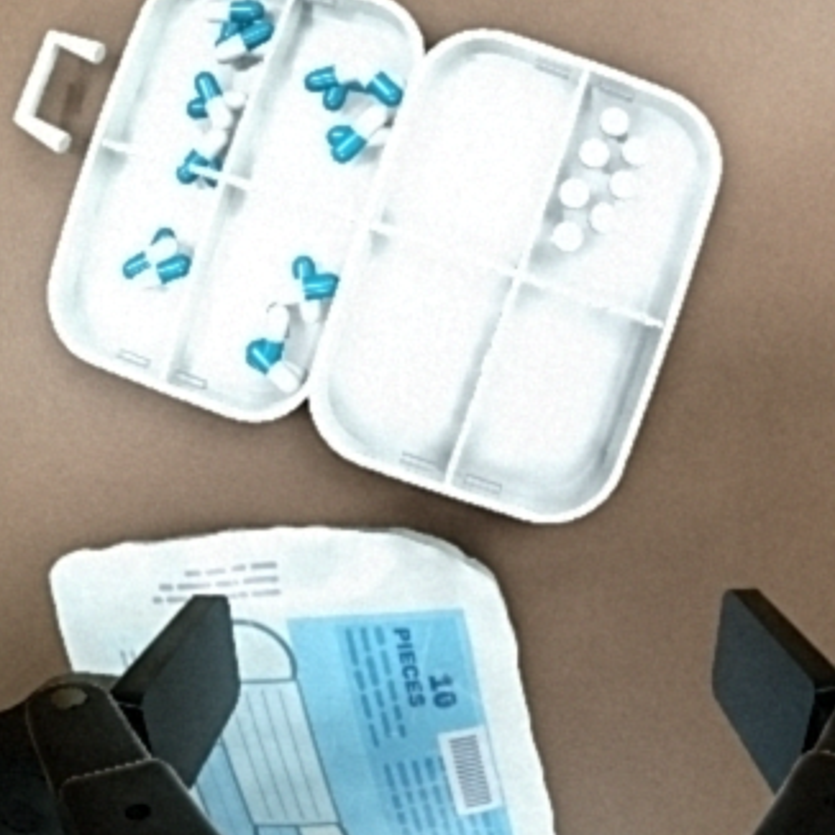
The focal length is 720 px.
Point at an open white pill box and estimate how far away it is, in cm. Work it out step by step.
Position in the image: (306, 188)
Opposite edges: (317, 429), (447, 41)
Span in the image = sqrt((447 - 317)**2 + (429 - 41)**2) = 409 px
Real span ~ 10.3 cm
Depth = focal length * real span / span in the image = 720 * 10.3 / 409 = 18.1 cm
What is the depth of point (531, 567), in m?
0.195
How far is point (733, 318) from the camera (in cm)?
19.1
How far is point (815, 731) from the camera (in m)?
0.079
